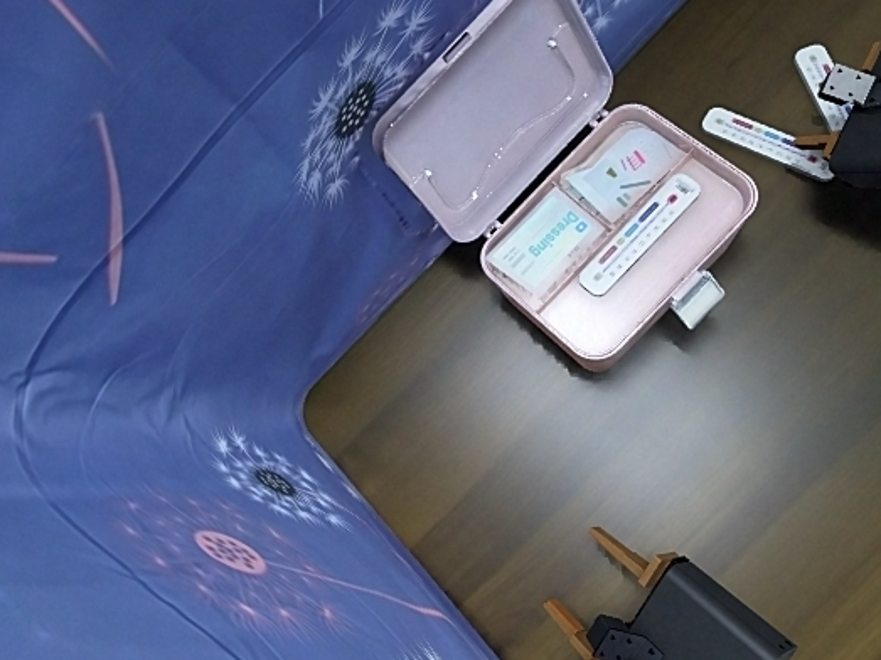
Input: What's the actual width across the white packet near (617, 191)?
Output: Probably around 55 mm.
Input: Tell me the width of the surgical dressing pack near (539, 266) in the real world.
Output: Best guess: 64 mm.
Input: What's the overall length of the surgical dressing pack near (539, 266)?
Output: It's 95 mm long.
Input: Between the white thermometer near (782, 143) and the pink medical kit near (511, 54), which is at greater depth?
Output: That would be the white thermometer.
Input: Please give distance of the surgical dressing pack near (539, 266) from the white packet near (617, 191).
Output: Around 105 mm, point to point.
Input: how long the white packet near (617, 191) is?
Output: It's about 94 mm long.
